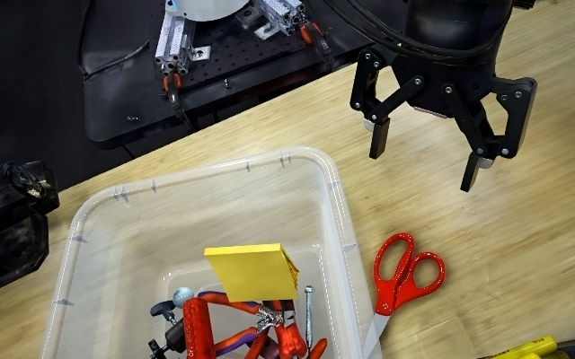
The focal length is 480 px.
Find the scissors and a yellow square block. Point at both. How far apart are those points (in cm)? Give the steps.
Scissors: at (384, 298), depth: about 49.8 cm
Yellow square block: at (260, 281), depth: about 48.5 cm
Offset in the image plane: about 12.9 cm
Depth offset = 49.8 - 48.5 = 1.3 cm
Total distance = sqrt(offset in the image plane^2 + depth offset^2) = sqrt(12.9^2 + 1.3^2) = 13.0 cm
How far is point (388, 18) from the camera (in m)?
0.831
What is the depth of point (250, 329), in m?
0.487
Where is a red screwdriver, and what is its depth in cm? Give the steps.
Pixel: (198, 319)
Edges: (184, 330), (211, 327)
Size in pixels = sqrt((211 - 184)^2 + (330 - 327)^2) = 27 px
True size: about 2.7 cm
Distance = focal length * true size / size in pixels = 480 * 2.7 / 27 = 48.0 cm
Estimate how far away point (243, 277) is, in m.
0.484
